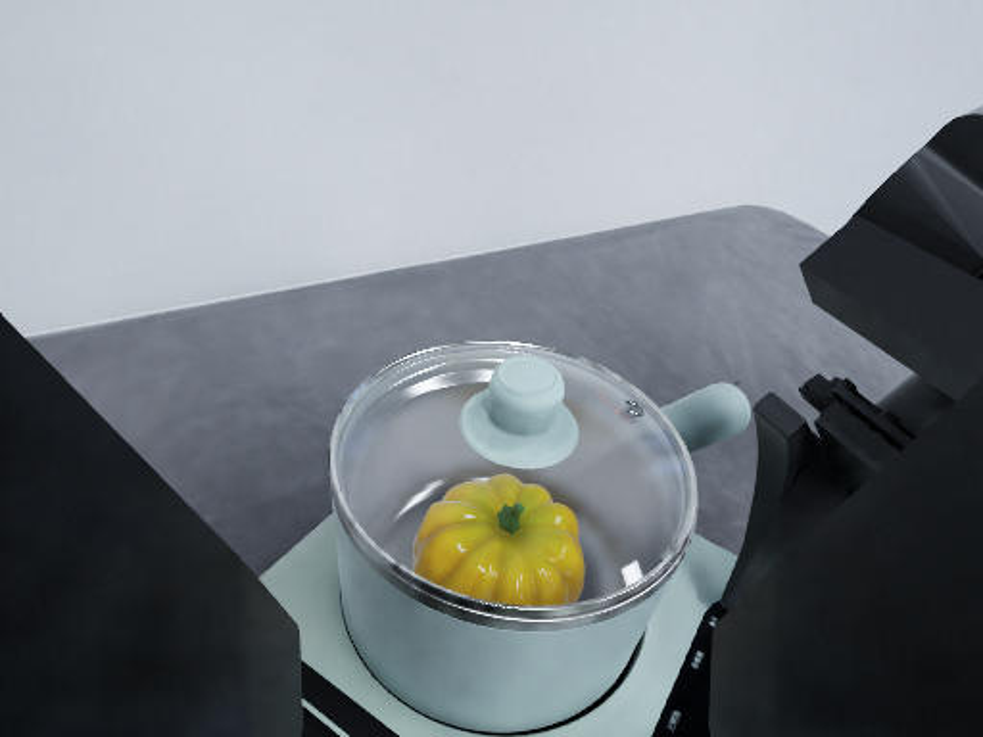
If I want the jaws centered on pixel (905, 356) vertically in the wrist view, how far up or down do I go?
0.020 metres up
What's the remaining forward stroke to the small green pot at (383, 615)?
(A) 0.073 metres (B) 0.115 metres (C) 0.046 metres (D) 0.182 metres
(D)
How much farther forward along the gripper's pointing direction is the lid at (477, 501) than the fingertips?
(A) 0.273 metres (B) 0.177 metres
(B)
Pixel (598, 688) — how much sideways and how much up or down to line up?
(A) 0.045 metres to the left and 0.129 metres down (B) 0.045 metres to the left and 0.129 metres up (C) 0.045 metres to the right and 0.129 metres down (D) 0.045 metres to the right and 0.129 metres up
(C)
Fingertips to pixel (406, 576): how far?
(A) 0.290 metres (B) 0.489 metres (C) 0.172 metres
(C)
